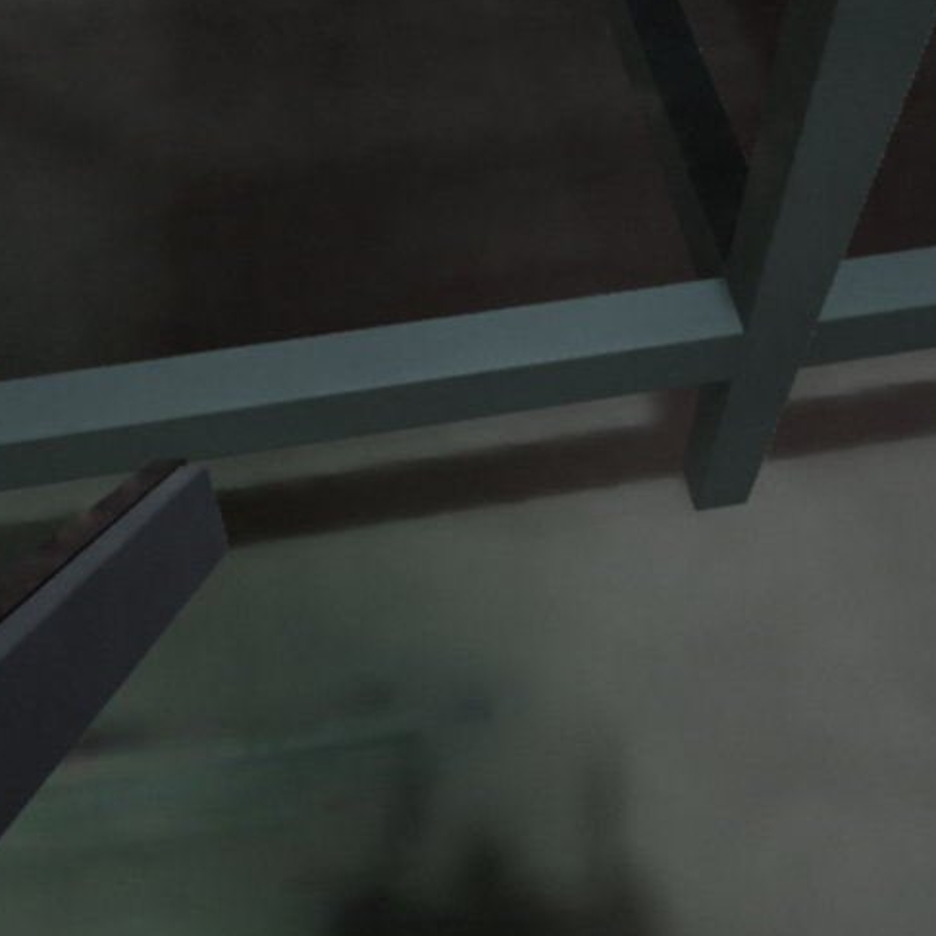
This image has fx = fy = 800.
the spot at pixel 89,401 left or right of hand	Left
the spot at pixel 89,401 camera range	39.9cm
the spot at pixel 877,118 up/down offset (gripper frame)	4.5cm up
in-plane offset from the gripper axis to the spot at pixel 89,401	23.7cm left and 7.9cm down
